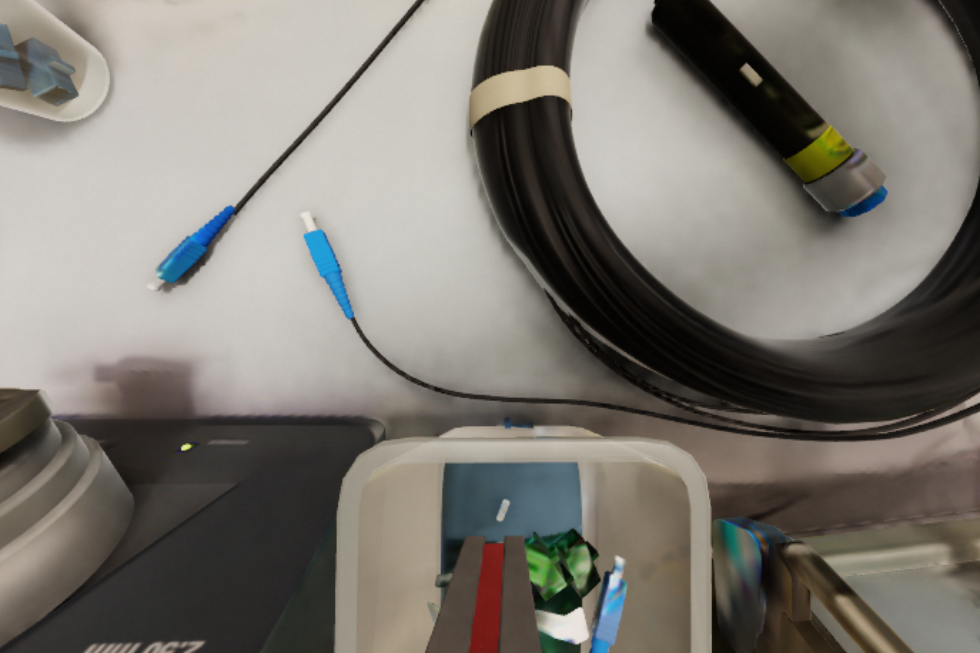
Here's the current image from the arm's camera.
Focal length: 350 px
**How far forward along the gripper's pointing direction does the green block at pixel (582,568) sit relative to the gripper's fingertips? Answer in centimeters.**
9.0

**The blue fiber connector at pixel (324,263) — how far ahead of the fingertips along the approach axis? Answer in centimeters.**
9.3

**Relative to where the hand is now, is the blue fiber connector at pixel (324,263) left or right?**
left

